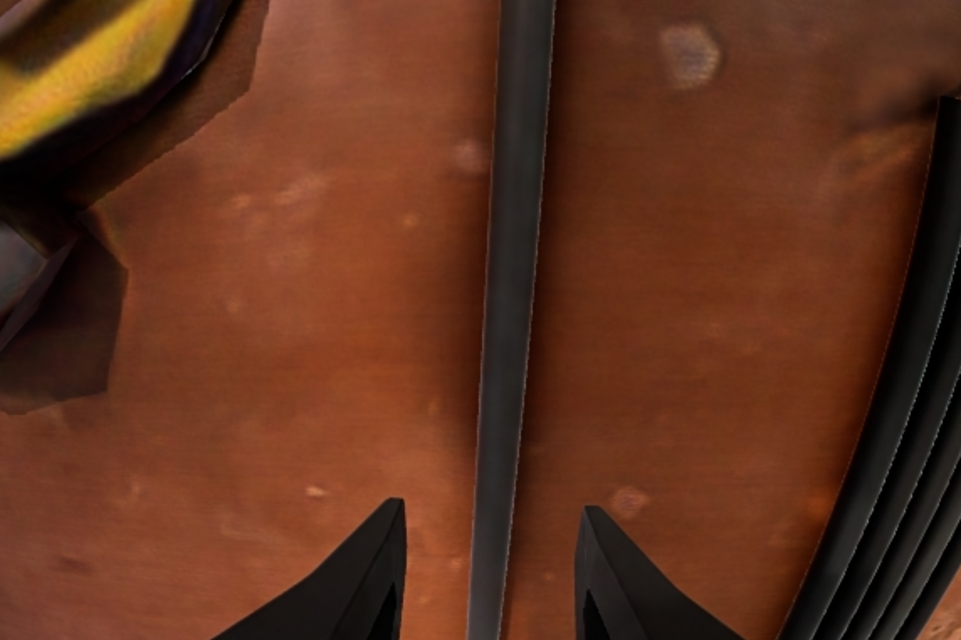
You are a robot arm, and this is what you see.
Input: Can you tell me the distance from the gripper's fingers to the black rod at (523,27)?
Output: approx. 8.9 centimeters
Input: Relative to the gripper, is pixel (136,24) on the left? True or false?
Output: true
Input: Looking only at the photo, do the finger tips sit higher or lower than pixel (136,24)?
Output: lower
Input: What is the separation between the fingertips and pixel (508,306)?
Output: approx. 4.5 centimeters
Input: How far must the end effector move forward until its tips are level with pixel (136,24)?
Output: approx. 3.6 centimeters
